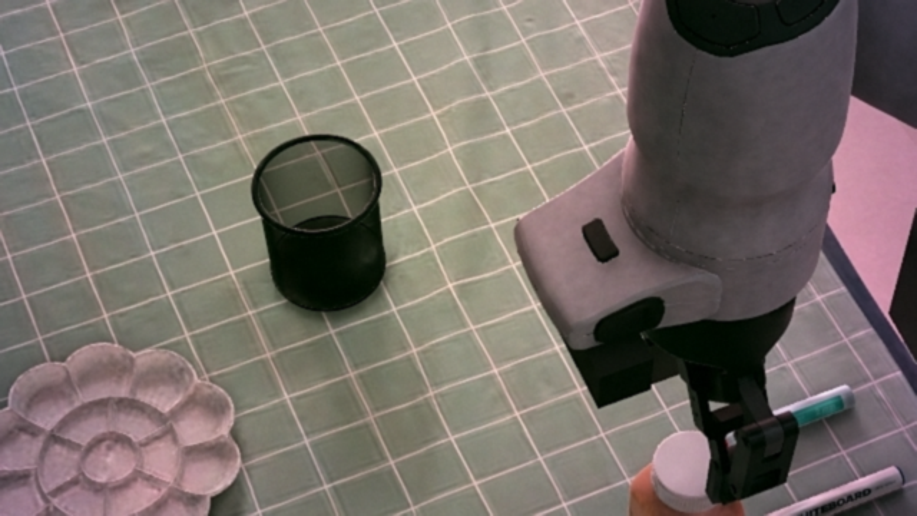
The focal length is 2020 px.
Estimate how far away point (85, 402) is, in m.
1.401
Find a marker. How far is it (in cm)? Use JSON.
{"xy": [821, 404], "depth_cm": 137.2}
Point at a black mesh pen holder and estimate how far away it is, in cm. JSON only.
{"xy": [313, 209], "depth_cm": 148.2}
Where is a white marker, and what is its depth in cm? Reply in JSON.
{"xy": [886, 482], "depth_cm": 133.8}
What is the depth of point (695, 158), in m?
0.777
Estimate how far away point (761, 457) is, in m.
0.913
